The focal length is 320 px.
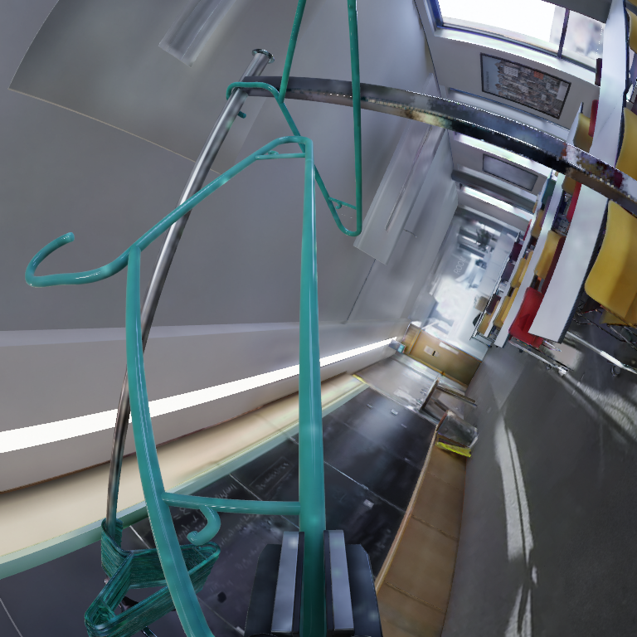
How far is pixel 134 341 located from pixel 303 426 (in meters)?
0.088

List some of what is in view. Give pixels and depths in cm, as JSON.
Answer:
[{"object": "green hanger", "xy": [355, 64], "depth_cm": 26.3}, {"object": "metal clothes rack", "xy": [558, 153], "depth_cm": 21.8}]

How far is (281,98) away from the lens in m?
0.353

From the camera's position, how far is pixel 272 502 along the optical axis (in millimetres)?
94

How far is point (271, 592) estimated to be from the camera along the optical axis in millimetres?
64

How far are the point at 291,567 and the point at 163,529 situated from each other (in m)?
0.046

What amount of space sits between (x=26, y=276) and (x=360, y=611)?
27.6 cm

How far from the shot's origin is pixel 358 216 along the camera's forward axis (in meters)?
0.454

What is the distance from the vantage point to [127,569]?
1.633 ft

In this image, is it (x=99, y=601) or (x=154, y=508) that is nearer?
(x=154, y=508)

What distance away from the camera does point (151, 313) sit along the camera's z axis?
0.454 m

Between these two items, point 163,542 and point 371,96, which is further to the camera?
point 371,96

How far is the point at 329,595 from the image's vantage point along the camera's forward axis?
0.201 ft

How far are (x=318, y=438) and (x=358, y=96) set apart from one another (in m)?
0.345

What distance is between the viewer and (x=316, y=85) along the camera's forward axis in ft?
1.076

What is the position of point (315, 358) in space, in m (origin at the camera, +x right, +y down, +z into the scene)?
(-0.001, 0.016, 0.129)

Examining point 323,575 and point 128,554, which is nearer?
point 323,575

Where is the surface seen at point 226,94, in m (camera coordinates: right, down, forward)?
(-0.137, -0.336, 0.393)
